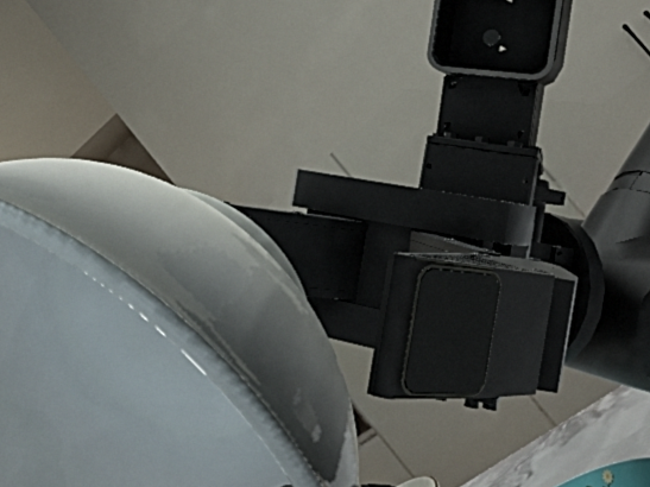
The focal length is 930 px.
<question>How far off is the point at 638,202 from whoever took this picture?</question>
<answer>45.3 cm</answer>
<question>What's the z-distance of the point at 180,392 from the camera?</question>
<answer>18.5 cm</answer>
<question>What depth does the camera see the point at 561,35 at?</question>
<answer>35.1 cm</answer>
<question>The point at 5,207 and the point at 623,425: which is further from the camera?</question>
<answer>the point at 623,425</answer>
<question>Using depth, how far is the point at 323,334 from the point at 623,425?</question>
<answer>57.2 cm</answer>
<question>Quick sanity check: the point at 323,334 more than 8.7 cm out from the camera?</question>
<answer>yes</answer>
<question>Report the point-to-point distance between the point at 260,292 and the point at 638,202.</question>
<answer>35.8 cm</answer>
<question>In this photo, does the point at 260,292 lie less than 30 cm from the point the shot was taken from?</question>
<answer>yes</answer>
